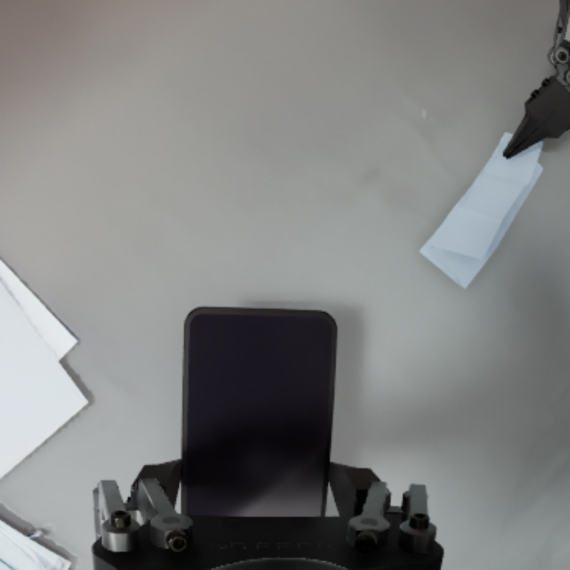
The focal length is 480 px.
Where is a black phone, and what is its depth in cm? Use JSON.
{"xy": [239, 357], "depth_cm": 21.6}
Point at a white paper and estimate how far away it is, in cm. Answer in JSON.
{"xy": [470, 227], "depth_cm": 24.0}
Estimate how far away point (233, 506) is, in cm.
21.8
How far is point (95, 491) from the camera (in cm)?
15.5
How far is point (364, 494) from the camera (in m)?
0.166
